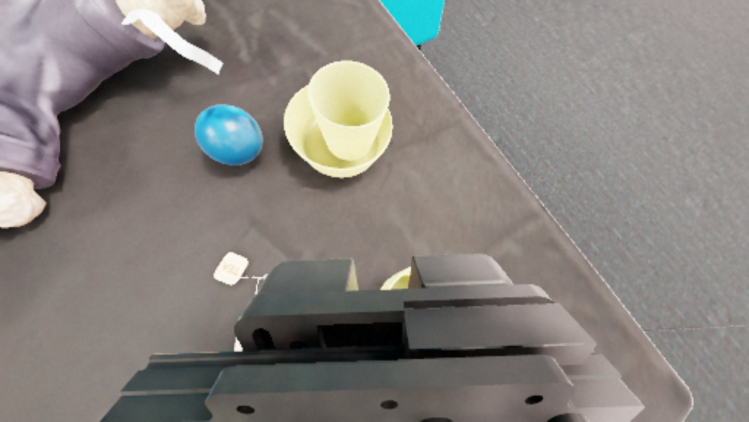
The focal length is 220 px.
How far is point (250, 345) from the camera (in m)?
0.042
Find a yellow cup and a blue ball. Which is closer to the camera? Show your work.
Yellow cup: at (359, 90), depth ~ 24.1 cm
Blue ball: at (234, 142), depth ~ 21.8 cm
Comparison: 21.8 < 24.1
Closer to the camera: blue ball
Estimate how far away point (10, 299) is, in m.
0.206
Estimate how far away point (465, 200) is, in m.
0.289
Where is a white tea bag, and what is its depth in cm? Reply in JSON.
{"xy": [236, 264], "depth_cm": 23.3}
